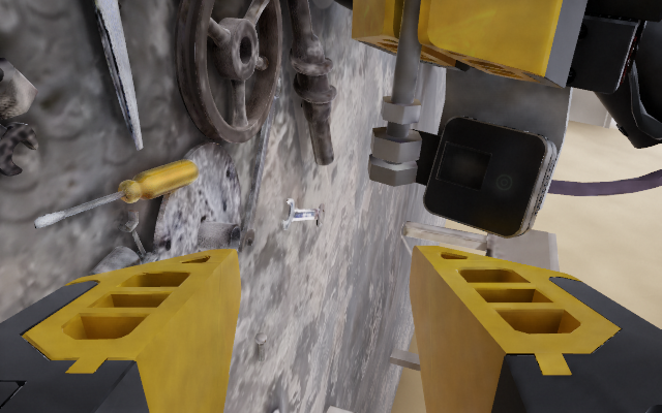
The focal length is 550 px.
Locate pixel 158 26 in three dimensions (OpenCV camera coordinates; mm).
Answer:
(-112, -117, 359)

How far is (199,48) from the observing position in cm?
37.1

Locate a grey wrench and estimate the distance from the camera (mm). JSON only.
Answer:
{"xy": [265, 135], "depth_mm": 534}

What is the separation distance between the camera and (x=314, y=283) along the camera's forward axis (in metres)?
0.821

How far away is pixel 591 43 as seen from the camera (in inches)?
7.33

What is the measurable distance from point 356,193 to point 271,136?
453 mm

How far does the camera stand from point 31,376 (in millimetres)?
65

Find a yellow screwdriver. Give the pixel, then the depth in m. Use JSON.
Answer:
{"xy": [147, 190], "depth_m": 0.345}

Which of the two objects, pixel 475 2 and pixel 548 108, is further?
pixel 548 108

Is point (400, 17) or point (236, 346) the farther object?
point (236, 346)

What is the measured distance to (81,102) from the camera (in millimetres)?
301

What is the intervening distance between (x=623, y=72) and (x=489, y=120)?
0.189 ft

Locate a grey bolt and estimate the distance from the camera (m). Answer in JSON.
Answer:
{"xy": [387, 160], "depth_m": 0.151}

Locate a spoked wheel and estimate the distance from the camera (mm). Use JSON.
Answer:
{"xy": [233, 59], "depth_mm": 421}

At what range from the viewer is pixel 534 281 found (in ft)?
0.330

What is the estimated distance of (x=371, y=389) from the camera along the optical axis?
1.632 meters

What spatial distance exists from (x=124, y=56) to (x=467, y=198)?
215mm

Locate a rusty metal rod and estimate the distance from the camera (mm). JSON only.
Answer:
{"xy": [317, 87], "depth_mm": 583}

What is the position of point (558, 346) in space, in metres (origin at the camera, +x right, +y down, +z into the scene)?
(0.030, 0.018, 0.072)

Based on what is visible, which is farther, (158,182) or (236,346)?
(236,346)

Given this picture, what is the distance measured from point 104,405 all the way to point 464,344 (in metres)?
0.054

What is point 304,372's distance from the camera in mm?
840
